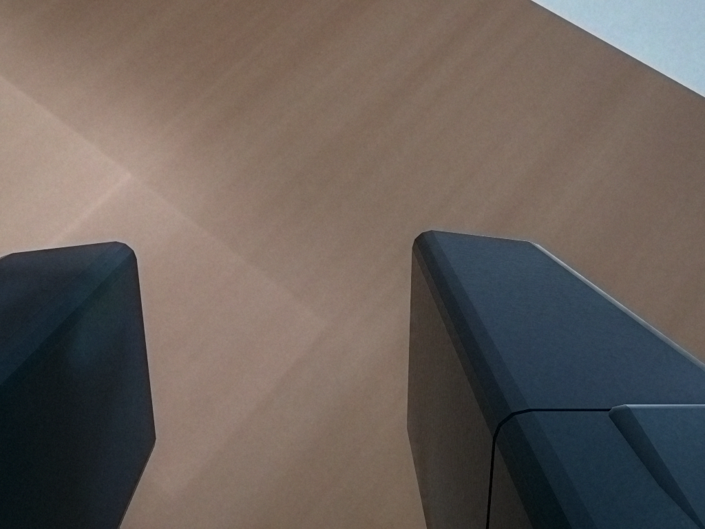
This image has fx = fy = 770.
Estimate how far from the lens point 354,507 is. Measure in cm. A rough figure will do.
15cm
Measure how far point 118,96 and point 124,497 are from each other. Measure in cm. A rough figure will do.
14cm
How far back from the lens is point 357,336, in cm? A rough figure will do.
17cm
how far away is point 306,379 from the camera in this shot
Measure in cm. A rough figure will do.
16cm
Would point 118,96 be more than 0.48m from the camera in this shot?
nope
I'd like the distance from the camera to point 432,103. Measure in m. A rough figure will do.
0.19m
